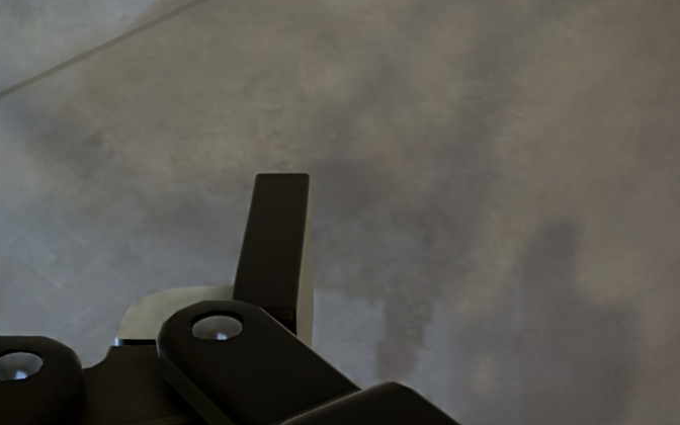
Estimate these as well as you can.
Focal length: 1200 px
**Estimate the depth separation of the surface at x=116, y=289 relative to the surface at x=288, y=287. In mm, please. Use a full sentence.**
The additional distance from the camera to the surface at x=116, y=289, beyond the surface at x=288, y=287, is 163 millimetres.

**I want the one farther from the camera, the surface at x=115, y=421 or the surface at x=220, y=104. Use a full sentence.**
Seen from the camera, of the surface at x=115, y=421 and the surface at x=220, y=104 the further one is the surface at x=220, y=104.

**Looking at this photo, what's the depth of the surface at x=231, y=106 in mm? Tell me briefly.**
The depth of the surface at x=231, y=106 is 267 millimetres.

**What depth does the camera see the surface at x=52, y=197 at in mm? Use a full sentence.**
From the viewpoint of this photo, the surface at x=52, y=197 is 279 millimetres away.

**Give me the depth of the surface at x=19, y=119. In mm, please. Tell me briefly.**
The surface at x=19, y=119 is at a depth of 271 millimetres.

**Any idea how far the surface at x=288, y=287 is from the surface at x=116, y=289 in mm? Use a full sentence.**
The distance from the surface at x=288, y=287 to the surface at x=116, y=289 is 170 millimetres.

